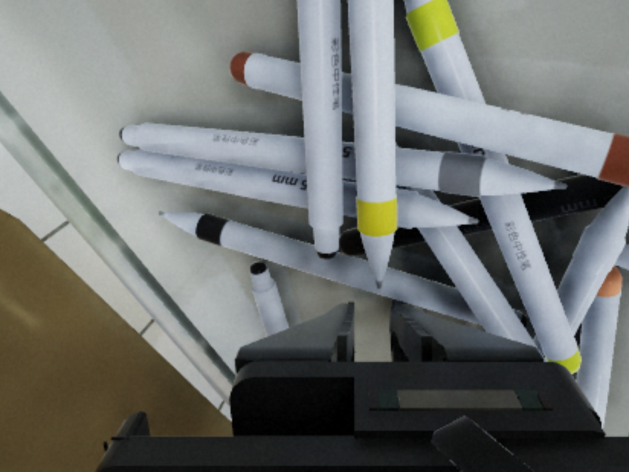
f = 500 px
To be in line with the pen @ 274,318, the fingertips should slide 3.8 centimeters left.
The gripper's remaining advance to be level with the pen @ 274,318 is 1.1 centimeters.
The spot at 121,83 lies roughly 11.9 centimeters from the fingertips.
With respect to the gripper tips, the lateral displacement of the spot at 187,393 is 7.5 centimeters left.
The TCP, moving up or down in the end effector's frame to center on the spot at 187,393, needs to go 3.9 centimeters down.
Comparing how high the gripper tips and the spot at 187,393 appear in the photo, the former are higher.
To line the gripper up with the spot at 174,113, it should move 6.7 centimeters left and 7.3 centimeters up.
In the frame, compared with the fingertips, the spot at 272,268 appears higher.
